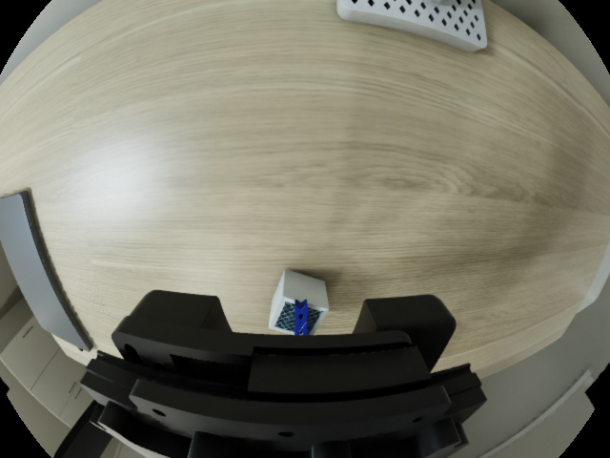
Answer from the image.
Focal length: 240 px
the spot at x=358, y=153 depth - 169 millimetres
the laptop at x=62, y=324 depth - 235 millimetres
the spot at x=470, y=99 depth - 148 millimetres
